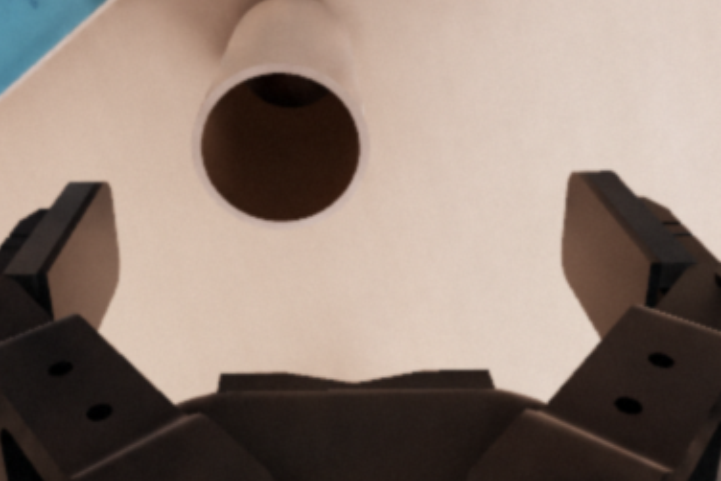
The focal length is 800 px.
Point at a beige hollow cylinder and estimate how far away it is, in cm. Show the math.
Pixel: (288, 35)
Edge pixels: (213, 81), (369, 151)
Size in the image = √((369 − 213)² + (151 − 81)²) = 171 px
True size ≈ 4.3 cm
Depth = focal length × true size ÷ size in the image = 800 × 4.3 ÷ 171 = 20.1 cm
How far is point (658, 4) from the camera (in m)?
0.28
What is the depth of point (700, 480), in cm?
8.7
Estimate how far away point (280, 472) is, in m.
0.08
